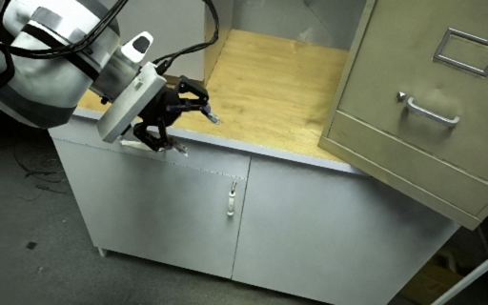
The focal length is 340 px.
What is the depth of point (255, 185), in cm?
98.6
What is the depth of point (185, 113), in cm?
91.0
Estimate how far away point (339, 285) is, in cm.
126.8
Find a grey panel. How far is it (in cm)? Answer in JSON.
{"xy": [130, 214], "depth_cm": 122.8}
